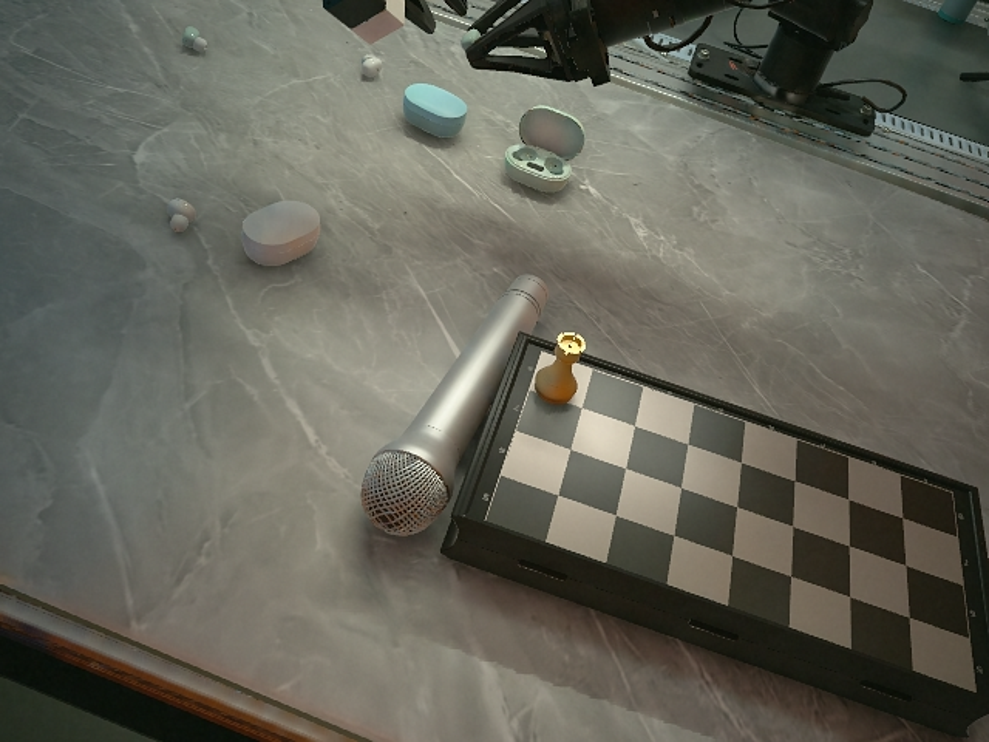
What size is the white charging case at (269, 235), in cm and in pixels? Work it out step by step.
Physical span ≈ 5.9 cm
Endpoints: (242, 245), (319, 220)
Apparent span = sqrt((319 - 242)^2 + (245 - 220)^2) = 81 px
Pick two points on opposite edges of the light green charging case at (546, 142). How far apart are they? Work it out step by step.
Physical span ≈ 6.9 cm
Endpoints: (528, 185), (561, 111)
Apparent span = sqrt((561 - 528)^2 + (185 - 111)^2) = 81 px
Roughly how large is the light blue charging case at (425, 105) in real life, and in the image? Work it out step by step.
Physical span ≈ 5.7 cm
Endpoints: (405, 95), (463, 124)
Apparent span = sqrt((463 - 405)^2 + (124 - 95)^2) = 65 px
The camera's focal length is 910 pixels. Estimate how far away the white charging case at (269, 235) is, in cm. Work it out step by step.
Distance from the camera = focal length * physical span / apparent span = 910 * 5.9 / 81 = 66.3 cm
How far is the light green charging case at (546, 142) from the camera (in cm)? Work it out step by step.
Distance from the camera = focal length * physical span / apparent span = 910 * 6.9 / 81 = 77.5 cm
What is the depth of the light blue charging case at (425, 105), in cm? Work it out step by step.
Distance from the camera = focal length * physical span / apparent span = 910 * 5.7 / 65 = 79.8 cm
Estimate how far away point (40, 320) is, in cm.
58.4
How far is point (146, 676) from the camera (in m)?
0.467
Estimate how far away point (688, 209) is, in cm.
81.7
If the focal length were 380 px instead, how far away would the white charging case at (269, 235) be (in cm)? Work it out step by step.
Distance from the camera = focal length * physical span / apparent span = 380 * 5.9 / 81 = 27.7 cm
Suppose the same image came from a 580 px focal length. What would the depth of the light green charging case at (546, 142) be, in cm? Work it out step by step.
Distance from the camera = focal length * physical span / apparent span = 580 * 6.9 / 81 = 49.4 cm
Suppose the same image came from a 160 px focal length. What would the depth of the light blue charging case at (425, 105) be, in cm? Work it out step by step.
Distance from the camera = focal length * physical span / apparent span = 160 * 5.7 / 65 = 14.0 cm
